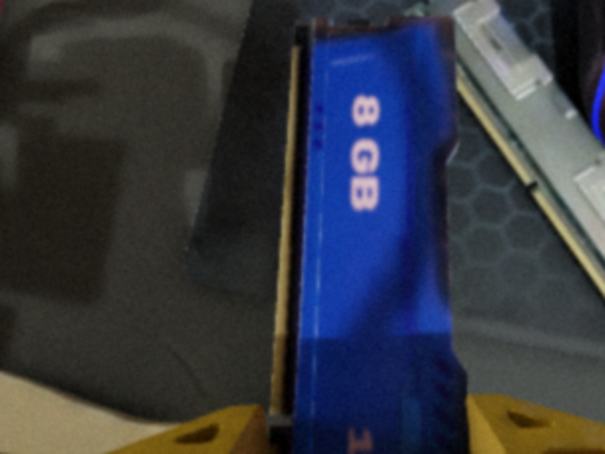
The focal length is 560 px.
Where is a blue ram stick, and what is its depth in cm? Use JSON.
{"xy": [368, 95], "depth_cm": 10.9}
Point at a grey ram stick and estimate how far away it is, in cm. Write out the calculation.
Location: (602, 211)
Opposite edges: (517, 172), (587, 122)
Size in the image = √((587 − 517)² + (172 − 122)²) = 86 px
Real size ≈ 3.0 cm
Depth = focal length × real size / size in the image = 560 × 3.0 / 86 = 19.5 cm
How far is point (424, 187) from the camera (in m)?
0.103
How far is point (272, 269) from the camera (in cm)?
18.7
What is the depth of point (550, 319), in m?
0.182
